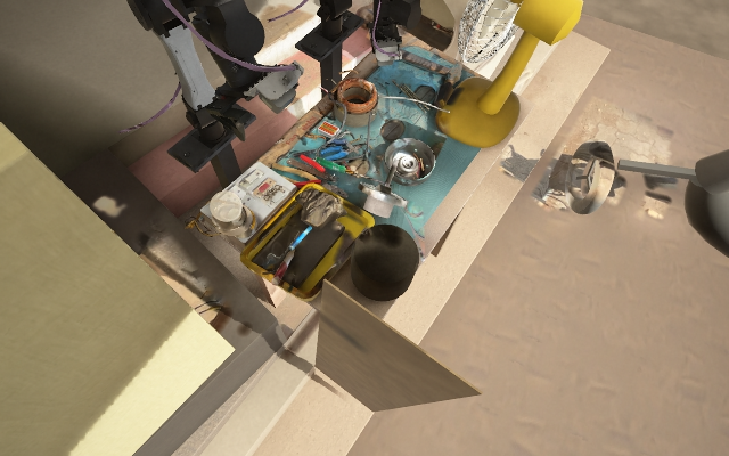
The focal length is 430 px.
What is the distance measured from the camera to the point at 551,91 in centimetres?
275.6

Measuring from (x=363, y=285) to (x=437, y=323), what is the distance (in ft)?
4.689

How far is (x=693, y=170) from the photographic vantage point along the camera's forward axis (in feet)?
6.958

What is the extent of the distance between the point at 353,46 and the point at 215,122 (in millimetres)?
1441

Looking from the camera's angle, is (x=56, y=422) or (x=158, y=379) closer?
(x=56, y=422)

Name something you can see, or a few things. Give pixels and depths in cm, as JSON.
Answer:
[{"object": "red handled pliers", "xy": [304, 159], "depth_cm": 111.5}, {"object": "motor stator", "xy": [359, 87], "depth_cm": 119.1}, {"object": "white switch box", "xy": [260, 179], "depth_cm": 104.2}, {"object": "silver disc", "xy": [384, 195], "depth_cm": 97.3}, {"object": "silver motor end cover", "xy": [406, 151], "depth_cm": 115.7}, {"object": "dark cylinder", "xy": [375, 276], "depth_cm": 87.2}]

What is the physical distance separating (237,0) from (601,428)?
2.335m

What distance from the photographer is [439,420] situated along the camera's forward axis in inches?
80.04

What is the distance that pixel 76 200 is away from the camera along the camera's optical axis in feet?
1.784

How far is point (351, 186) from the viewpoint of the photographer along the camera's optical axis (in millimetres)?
1102

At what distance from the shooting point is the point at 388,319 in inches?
80.26

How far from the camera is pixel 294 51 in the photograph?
222.0 centimetres

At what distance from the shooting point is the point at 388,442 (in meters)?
1.978

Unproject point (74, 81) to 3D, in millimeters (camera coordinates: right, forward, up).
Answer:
(-1261, 1887, 637)

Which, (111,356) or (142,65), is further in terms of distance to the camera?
(142,65)

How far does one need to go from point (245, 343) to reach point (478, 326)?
4.216ft

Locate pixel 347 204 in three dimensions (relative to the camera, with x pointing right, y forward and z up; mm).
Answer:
(-39, 1022, 55)

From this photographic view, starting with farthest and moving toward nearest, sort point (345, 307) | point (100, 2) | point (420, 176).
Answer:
point (100, 2), point (420, 176), point (345, 307)
